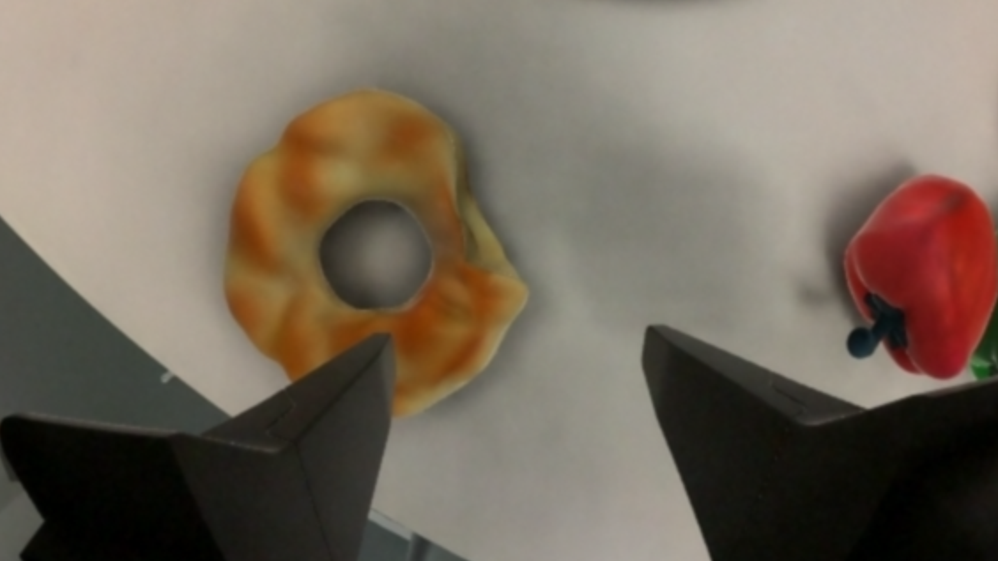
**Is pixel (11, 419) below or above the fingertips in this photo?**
below

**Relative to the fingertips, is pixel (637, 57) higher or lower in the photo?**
higher

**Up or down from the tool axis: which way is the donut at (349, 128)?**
up

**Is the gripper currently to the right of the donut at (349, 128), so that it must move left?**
yes

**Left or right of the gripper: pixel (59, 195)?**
left

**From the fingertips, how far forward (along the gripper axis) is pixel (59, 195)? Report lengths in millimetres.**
70 millimetres

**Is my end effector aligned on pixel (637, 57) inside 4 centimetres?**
no

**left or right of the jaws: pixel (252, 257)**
left

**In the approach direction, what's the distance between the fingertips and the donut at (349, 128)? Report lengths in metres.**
0.04 metres

